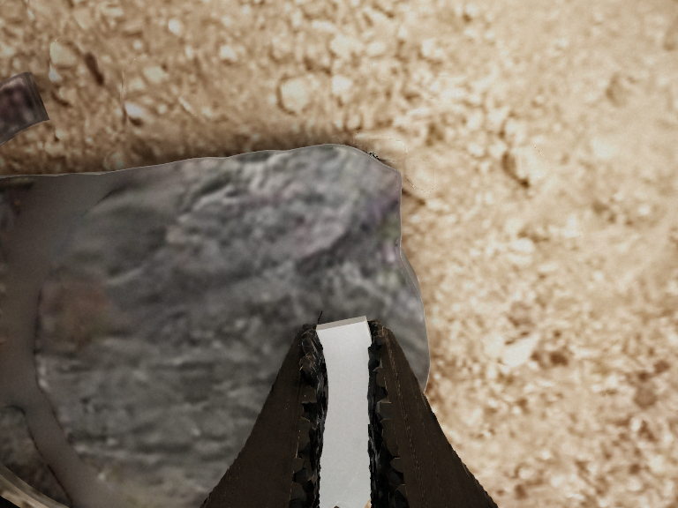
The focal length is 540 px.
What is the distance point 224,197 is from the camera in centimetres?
12.1

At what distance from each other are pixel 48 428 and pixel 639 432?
0.485ft

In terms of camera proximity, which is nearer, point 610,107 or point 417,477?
point 417,477

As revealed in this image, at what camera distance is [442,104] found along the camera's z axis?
0.431 feet

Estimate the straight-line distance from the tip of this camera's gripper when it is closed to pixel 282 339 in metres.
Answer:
0.019

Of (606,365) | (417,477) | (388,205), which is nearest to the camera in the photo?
(417,477)

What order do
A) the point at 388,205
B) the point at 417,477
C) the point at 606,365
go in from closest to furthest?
1. the point at 417,477
2. the point at 388,205
3. the point at 606,365

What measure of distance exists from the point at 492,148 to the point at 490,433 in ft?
0.248

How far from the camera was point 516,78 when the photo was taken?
0.131 metres

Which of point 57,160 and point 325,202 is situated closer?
point 325,202

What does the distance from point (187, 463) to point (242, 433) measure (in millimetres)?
15

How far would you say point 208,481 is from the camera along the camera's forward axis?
125 millimetres

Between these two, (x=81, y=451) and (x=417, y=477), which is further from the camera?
(x=81, y=451)

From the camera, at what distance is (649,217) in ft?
0.441

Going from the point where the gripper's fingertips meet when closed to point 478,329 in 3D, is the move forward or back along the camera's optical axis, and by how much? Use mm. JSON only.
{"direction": "forward", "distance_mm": 33}

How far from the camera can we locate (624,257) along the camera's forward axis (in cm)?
13.4

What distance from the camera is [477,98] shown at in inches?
5.18

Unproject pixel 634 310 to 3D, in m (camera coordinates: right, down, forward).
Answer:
(0.075, 0.014, 0.138)

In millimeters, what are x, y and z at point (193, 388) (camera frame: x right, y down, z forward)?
(-33, 31, 124)

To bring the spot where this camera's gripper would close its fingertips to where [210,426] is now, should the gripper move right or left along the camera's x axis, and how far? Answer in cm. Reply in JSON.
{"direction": "left", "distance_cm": 3.0}

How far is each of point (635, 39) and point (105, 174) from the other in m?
0.128

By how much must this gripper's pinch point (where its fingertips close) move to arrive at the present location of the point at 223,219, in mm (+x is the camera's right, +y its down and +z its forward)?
(-27, -26, 12)

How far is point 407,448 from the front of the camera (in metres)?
0.072

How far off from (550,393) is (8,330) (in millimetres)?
134

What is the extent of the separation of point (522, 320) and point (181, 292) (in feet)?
0.278

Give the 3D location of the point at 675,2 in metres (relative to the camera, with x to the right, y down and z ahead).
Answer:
(0.078, -0.058, 0.126)

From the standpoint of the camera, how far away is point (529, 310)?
13.9 cm
